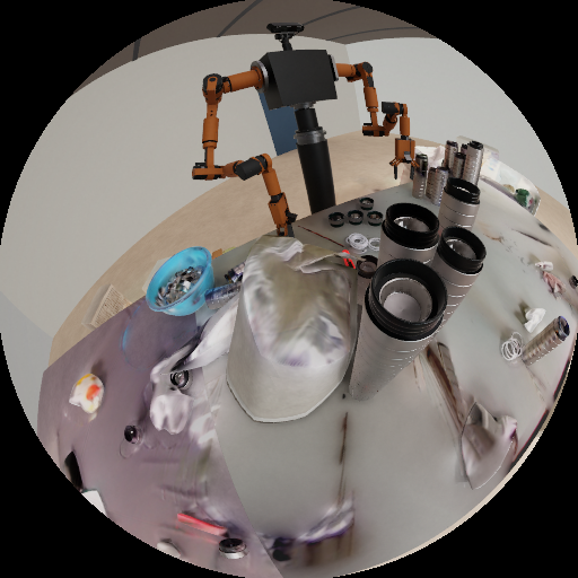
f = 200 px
The distance from the camera to point (259, 335) comes out to 13.1 inches.
The range from the camera to the crumpled grey sheet at (297, 282) is 15.3 inches.
Relative to the camera, point (269, 352) sits at a depth of 12.5 inches.
Between point (445, 296) and point (326, 301), the more distant from the lens is point (326, 301).
Between point (425, 305) and point (369, 79), the one closer to the camera is point (425, 305).
Straight-line distance, point (269, 352) to the crumpled grey sheet at (297, 282): 5.7 inches.
